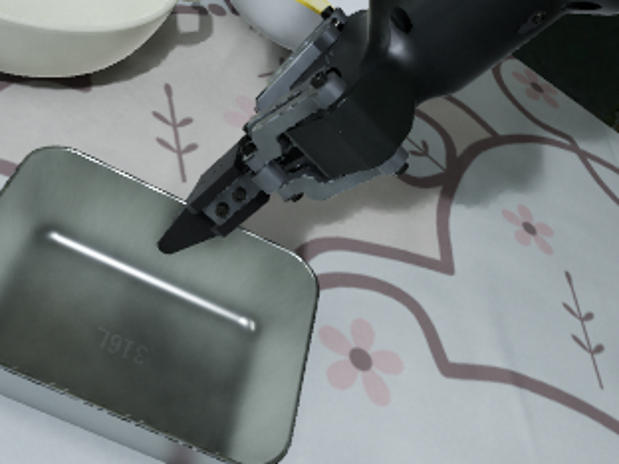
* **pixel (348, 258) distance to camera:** 369 millimetres
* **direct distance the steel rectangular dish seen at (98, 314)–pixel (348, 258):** 147 millimetres
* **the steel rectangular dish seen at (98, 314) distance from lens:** 274 millimetres
